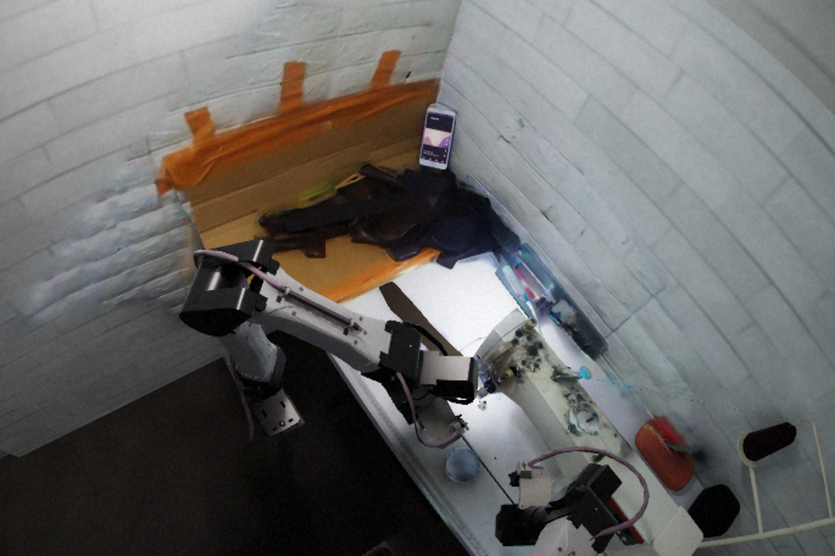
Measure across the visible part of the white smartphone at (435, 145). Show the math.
Real size ≈ 15.7 cm
Opposite edges: (432, 168), (442, 110)
Apparent size = √((442 − 432)² + (168 − 110)²) = 59 px
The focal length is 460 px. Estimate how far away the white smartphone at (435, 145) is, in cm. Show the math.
Distance = focal length × real size ÷ apparent size = 460 × 15.7 ÷ 59 = 122.4 cm
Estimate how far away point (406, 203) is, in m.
1.125
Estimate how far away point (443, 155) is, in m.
1.196
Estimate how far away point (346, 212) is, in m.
1.073
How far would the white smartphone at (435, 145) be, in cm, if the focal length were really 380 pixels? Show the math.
Distance = focal length × real size ÷ apparent size = 380 × 15.7 ÷ 59 = 101.1 cm
